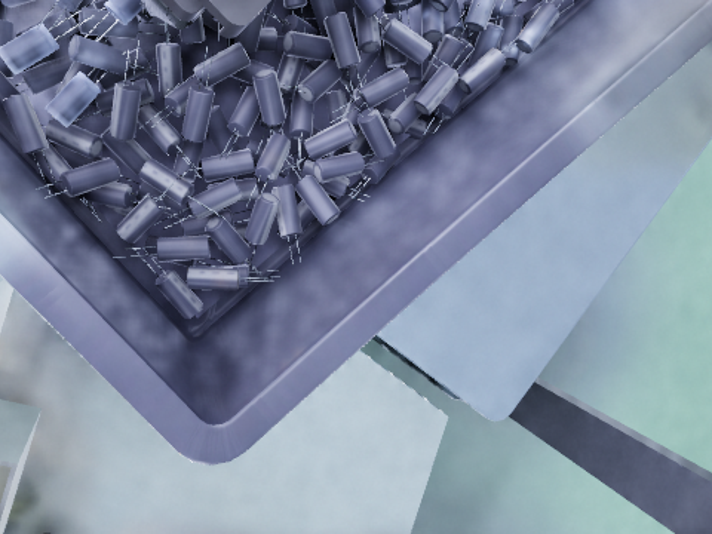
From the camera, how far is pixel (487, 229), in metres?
Depth: 0.283 metres.
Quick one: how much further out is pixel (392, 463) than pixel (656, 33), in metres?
About 0.138 metres.
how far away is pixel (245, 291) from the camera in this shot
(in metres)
Maybe 0.389 metres.
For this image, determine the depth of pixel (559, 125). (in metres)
Approximately 0.289 metres.
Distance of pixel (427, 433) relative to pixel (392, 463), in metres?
The distance is about 0.030 metres.
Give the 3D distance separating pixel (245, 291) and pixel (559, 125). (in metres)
I'd say 0.193 metres.
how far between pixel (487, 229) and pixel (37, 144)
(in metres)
About 0.214 metres, straight-line.
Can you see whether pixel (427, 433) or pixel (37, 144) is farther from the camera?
Pixel (427, 433) is the more distant one.
